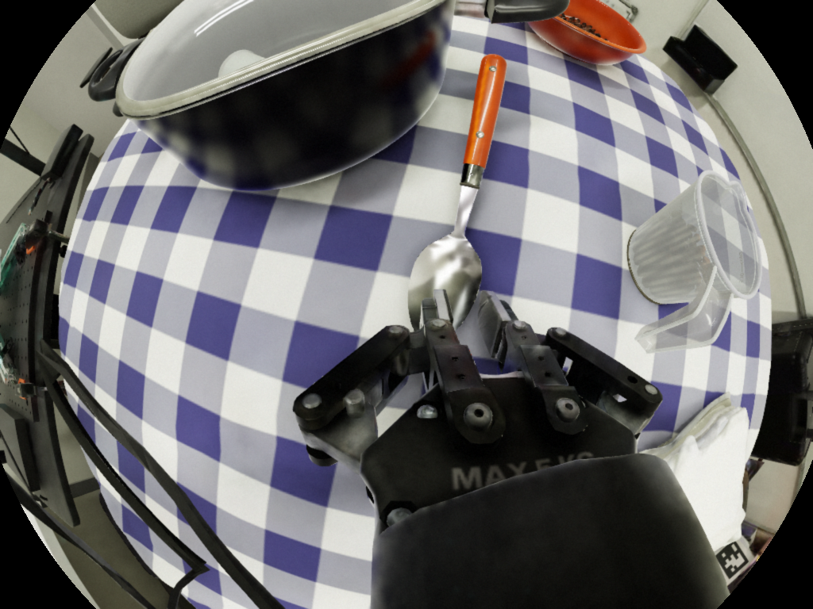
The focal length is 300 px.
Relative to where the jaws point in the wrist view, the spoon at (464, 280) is 0.9cm up.
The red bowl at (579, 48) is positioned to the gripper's right.
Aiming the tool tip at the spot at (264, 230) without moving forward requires 13.1cm to the left and 3.7cm up.
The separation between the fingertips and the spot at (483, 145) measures 9.7cm.
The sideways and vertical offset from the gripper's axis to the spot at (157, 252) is 24.3cm to the left and 3.0cm up.
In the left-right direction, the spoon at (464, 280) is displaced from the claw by 0.3cm to the right.
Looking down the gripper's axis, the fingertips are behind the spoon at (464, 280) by 1.5cm.
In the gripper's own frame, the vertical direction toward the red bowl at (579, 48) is up.
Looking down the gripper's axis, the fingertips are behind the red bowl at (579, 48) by 13.6cm.
